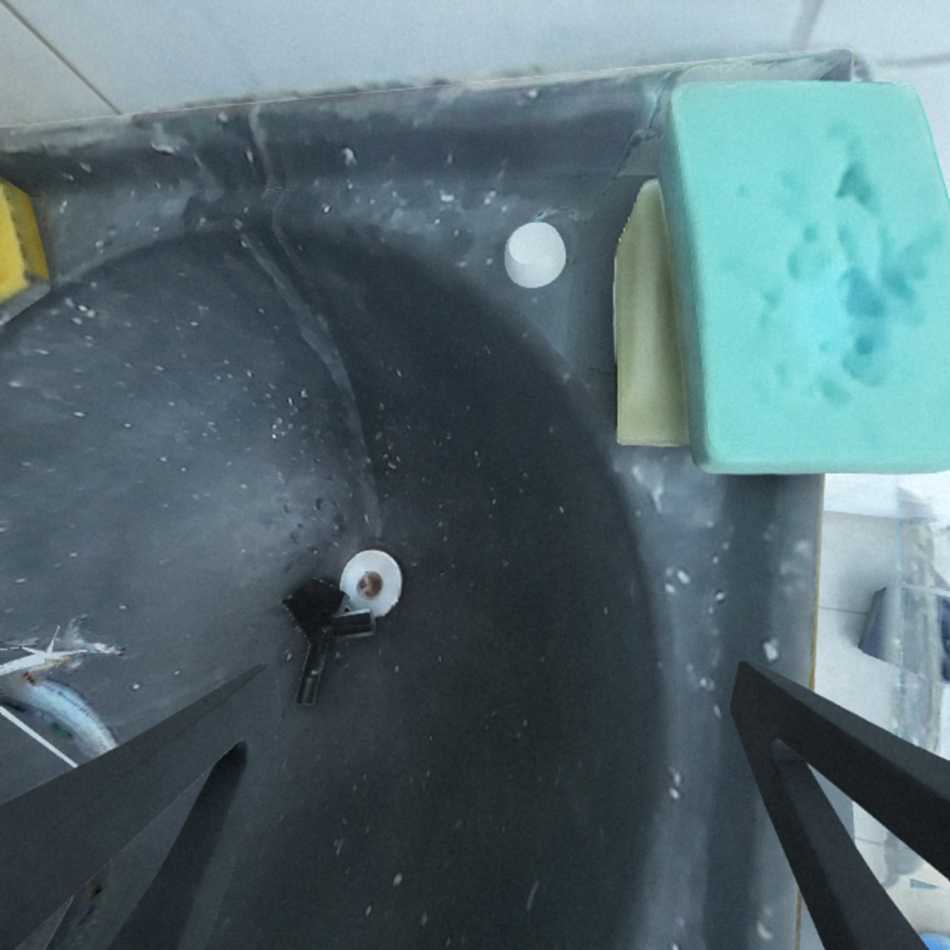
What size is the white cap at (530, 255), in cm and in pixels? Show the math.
Physical size: about 2.5 cm
Opposite edges: (504, 255), (565, 255)
Size in the image = 565 - 504 = 61 px
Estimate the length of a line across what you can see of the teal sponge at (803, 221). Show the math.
Physical size: about 11.3 cm
Opposite edges: (803, 80), (803, 473)
Size in the image = 473 - 80 = 393 px
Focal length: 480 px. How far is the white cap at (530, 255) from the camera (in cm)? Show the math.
Depth = focal length * physical size / size in the image = 480 * 2.5 / 61 = 19.7 cm
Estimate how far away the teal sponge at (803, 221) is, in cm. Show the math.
Depth = focal length * physical size / size in the image = 480 * 11.3 / 393 = 13.8 cm
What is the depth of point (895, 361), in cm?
12.9
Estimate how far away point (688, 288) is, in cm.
13.7
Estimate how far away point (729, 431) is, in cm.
12.8
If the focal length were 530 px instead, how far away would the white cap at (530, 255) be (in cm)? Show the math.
Depth = focal length * physical size / size in the image = 530 * 2.5 / 61 = 21.7 cm
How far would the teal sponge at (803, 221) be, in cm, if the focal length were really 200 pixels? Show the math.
Depth = focal length * physical size / size in the image = 200 * 11.3 / 393 = 5.8 cm
